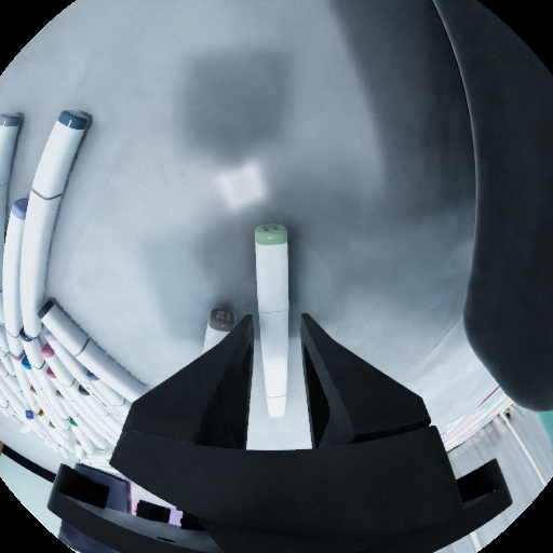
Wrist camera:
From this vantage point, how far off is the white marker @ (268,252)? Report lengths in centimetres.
about 9.4 cm
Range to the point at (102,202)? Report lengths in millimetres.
about 84 mm
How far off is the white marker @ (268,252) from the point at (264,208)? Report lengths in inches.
about 0.8 in
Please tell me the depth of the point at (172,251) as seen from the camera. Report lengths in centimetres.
about 10.2 cm
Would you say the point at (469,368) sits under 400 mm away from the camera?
yes
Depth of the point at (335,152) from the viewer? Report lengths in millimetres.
about 90 mm
